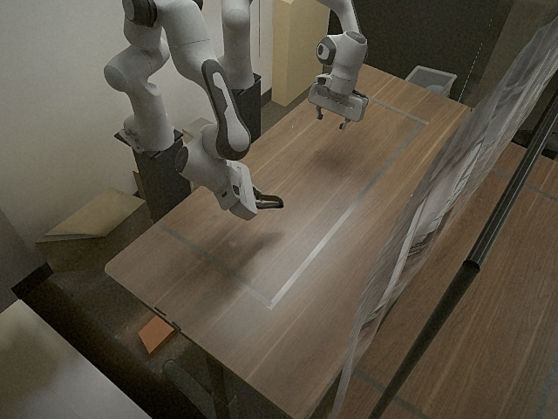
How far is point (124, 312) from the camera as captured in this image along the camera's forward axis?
2218mm

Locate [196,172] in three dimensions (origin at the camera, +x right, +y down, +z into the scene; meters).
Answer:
(-0.219, -0.098, 1.201)

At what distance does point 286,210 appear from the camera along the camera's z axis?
1.54 metres

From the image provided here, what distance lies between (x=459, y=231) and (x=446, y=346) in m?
0.44

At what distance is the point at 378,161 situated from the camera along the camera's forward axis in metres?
1.71

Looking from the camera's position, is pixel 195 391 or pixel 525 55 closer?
pixel 525 55

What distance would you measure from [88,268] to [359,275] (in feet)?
5.20

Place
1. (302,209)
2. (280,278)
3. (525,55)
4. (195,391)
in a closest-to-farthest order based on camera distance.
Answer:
(525,55), (280,278), (302,209), (195,391)

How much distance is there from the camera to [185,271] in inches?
53.84

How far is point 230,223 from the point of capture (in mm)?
1493

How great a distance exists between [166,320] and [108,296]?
45.22 inches

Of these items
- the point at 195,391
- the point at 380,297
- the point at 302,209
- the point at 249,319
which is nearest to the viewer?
the point at 380,297

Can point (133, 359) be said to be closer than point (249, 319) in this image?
No

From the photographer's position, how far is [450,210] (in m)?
1.18

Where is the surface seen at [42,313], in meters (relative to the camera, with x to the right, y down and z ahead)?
(-1.158, 0.509, 2.200)

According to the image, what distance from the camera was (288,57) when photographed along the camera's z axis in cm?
301.7

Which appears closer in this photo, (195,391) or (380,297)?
(380,297)

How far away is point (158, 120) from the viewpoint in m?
1.62

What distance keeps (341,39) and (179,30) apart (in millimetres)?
527

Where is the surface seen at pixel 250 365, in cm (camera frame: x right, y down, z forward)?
(-7.5, 40.8, 119.0)

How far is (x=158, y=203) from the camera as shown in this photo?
6.349ft

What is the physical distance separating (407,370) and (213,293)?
2.328 ft

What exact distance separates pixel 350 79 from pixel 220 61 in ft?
2.40
